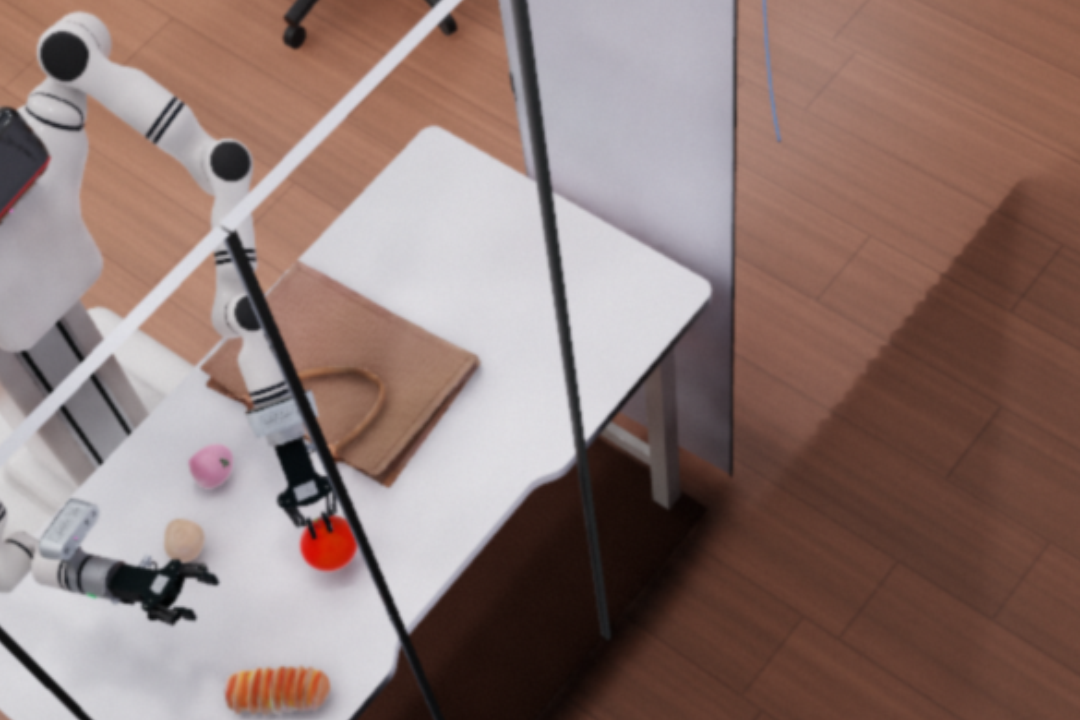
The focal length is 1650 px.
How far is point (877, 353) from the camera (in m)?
3.365
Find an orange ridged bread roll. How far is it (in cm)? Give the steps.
Location: (294, 695)
Endpoints: (225, 692), (330, 688)
Apparent span = √((330 − 225)² + (692 − 688)²) = 105 px
Actual span ≈ 15.2 cm
Distance = focal length × actual span ÷ apparent span = 1650 × 15.2 ÷ 105 = 238.9 cm
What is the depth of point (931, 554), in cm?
315.4
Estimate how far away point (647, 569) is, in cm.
321.3
